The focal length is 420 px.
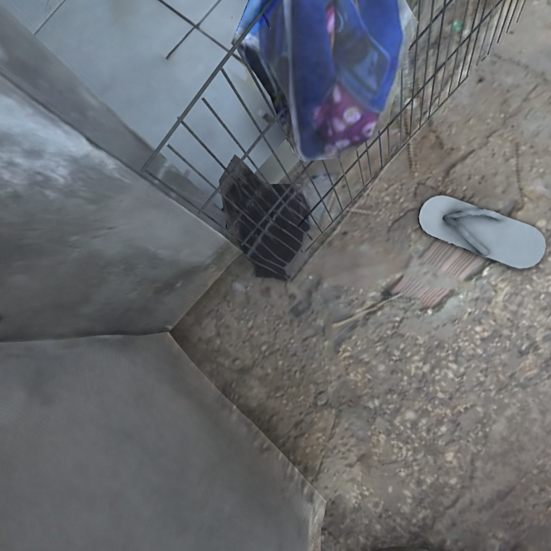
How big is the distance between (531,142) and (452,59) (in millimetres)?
250

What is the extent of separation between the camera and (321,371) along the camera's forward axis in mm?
915

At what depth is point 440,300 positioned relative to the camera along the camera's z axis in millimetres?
898

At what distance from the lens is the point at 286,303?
36.89 inches

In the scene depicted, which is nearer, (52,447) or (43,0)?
(52,447)

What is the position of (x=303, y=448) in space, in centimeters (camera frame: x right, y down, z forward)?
(5.4, 36.0, 90.8)

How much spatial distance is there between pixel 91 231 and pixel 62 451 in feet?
0.770

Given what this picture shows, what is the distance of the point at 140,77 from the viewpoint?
891 mm

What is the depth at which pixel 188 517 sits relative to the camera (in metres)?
0.503

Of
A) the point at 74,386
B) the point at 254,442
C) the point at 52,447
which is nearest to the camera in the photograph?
the point at 52,447

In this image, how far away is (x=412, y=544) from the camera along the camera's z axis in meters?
0.864

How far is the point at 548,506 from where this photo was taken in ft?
2.754

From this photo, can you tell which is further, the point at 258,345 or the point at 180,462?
the point at 258,345

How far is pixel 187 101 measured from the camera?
86.6 cm

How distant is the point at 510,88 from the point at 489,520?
2.858 feet

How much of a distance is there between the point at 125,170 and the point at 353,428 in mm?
717

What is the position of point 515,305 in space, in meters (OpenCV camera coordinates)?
(0.475, 0.056, 0.883)

